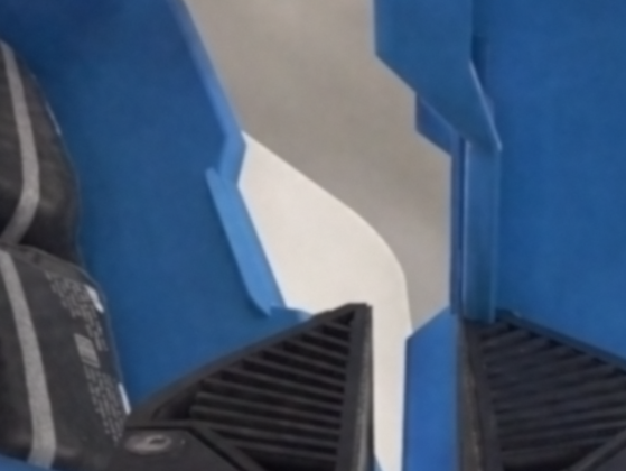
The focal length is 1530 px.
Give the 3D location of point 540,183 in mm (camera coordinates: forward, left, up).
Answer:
(184, -28, 6)

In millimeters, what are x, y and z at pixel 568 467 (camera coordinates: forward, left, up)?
(147, -25, -22)

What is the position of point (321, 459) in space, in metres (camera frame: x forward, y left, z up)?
(0.146, -0.001, -0.021)

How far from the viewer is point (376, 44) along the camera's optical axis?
160mm

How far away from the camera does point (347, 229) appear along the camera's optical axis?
79.9 cm

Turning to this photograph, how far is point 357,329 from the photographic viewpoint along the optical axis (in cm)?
18.2

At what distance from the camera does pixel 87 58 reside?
64.2cm

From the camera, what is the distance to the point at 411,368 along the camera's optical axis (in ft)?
1.110

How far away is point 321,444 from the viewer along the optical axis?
0.489 feet

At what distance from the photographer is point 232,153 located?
576mm

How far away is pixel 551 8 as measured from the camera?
0.557ft

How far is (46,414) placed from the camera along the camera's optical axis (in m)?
0.447
